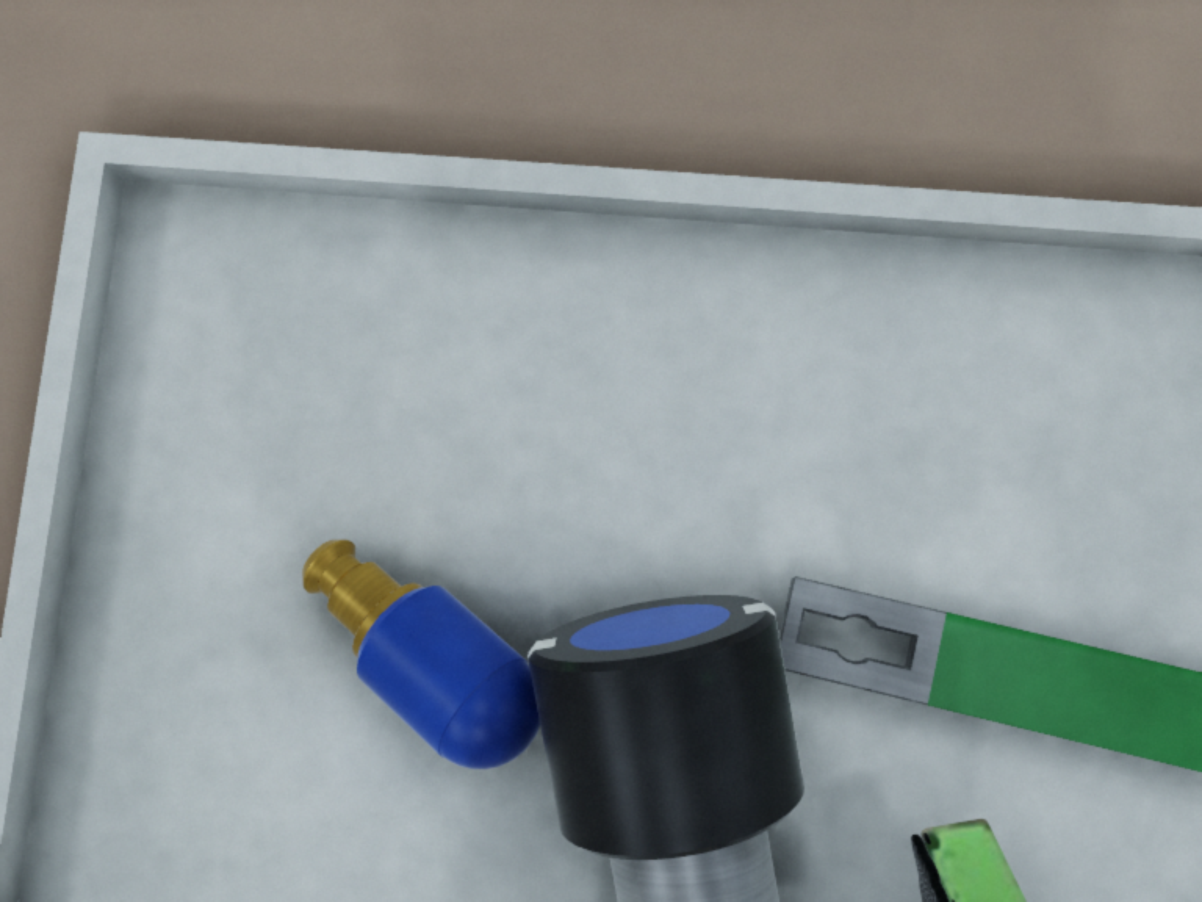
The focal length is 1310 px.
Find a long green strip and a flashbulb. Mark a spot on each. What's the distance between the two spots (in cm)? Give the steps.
Long green strip: pixel (1096, 692), depth ≈ 19.1 cm
Flashbulb: pixel (426, 678), depth ≈ 18.1 cm
Difference across the image ≈ 9.6 cm
Depth difference = 19.1 - 18.1 = 1.0 cm
Total distance = sqrt(difference across the image^2 + depth difference^2) = sqrt(9.6^2 + 1.0^2) = 9.7 cm
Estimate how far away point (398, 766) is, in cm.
19.9
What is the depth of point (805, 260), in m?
0.21
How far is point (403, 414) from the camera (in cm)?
20.7
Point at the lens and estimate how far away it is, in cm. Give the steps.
Pixel: (678, 750)
Opposite edges: (550, 778), (796, 737)
Apparent size = sqrt((796 - 550)^2 + (778 - 737)^2) = 249 px
Real size ≈ 3.3 cm
Distance = focal length * real size / apparent size = 1310 * 3.3 / 249 = 17.4 cm
